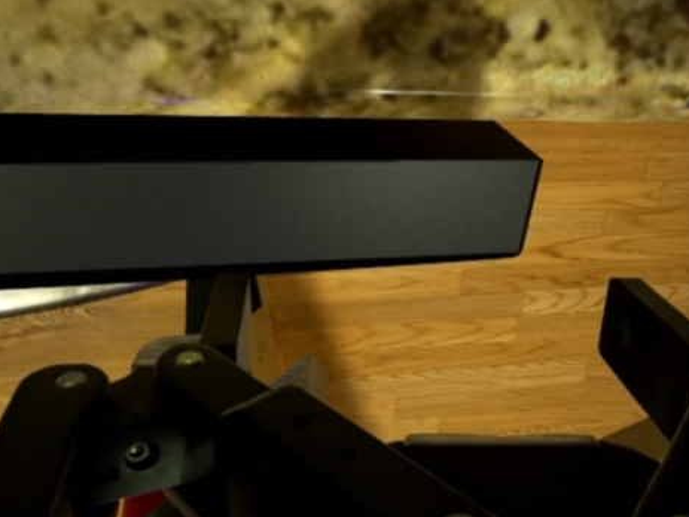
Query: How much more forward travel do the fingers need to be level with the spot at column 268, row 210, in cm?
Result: Around 7.7 cm forward.
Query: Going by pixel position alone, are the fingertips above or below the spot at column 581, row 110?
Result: In the image, the fingertips are below the spot at column 581, row 110.
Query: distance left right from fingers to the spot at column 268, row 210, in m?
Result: 0.046 m left.
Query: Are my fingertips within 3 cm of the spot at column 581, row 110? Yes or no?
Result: no
